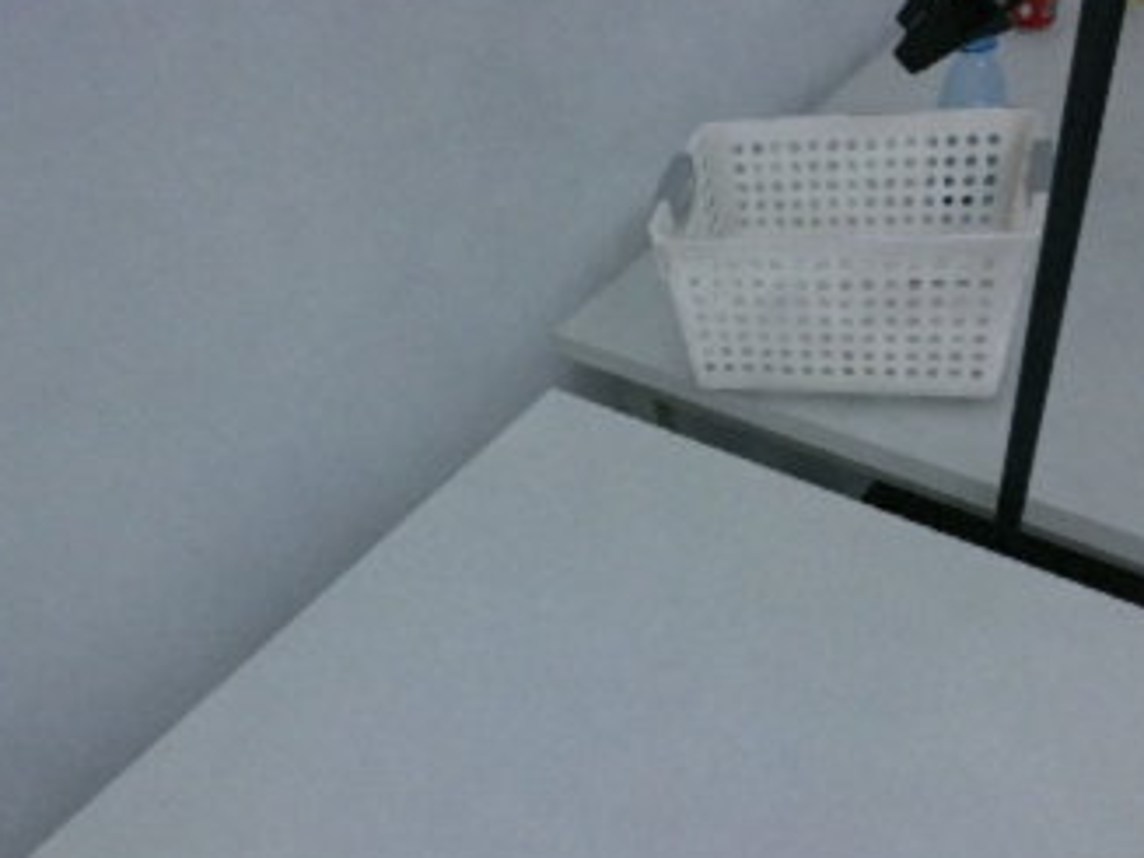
Question: Measure the width of the white basket from the image. (in centimetres) Answer in a sentence.
Answer: In reality, the white basket is 24.8 centimeters wide.

Question: Give the depth of the white basket relative to the camera. (in centimetres) Answer in a sentence.
Answer: Relative to the camera, the white basket sits at a depth of 64.3 centimeters.

